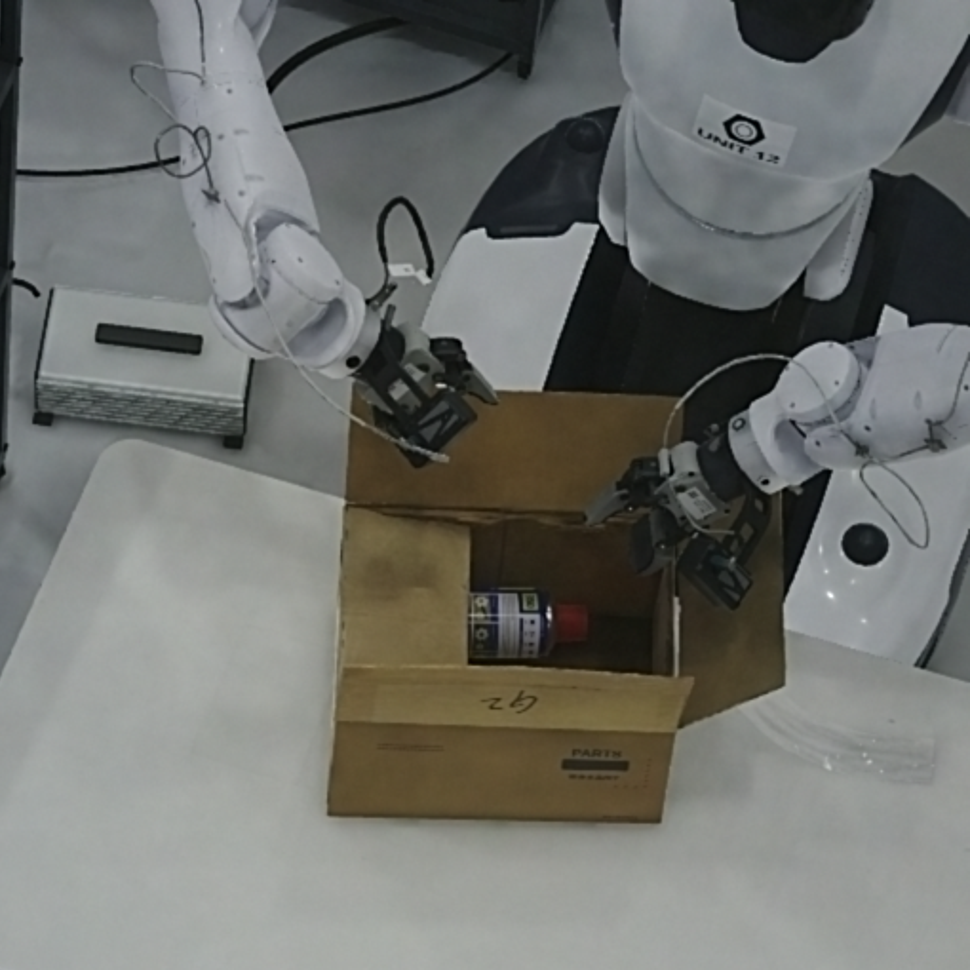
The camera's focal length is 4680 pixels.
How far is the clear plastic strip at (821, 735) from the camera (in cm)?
451.6
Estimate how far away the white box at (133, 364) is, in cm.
519.5
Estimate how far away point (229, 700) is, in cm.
435.7
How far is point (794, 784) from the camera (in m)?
4.34
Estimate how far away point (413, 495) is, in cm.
428.9
